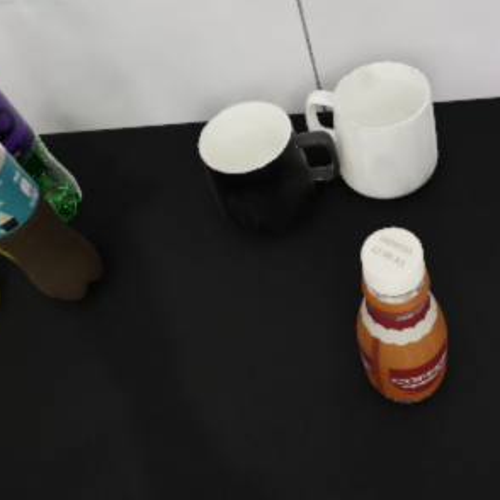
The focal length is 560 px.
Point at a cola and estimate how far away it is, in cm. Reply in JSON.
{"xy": [68, 262], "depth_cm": 48.9}
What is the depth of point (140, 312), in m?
0.507
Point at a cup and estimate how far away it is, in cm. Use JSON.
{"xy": [264, 142], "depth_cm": 54.6}
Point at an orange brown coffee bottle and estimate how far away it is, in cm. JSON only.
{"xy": [400, 296], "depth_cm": 30.0}
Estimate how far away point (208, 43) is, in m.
0.546
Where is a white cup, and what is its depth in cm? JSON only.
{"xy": [402, 155], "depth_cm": 47.5}
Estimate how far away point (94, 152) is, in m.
0.641
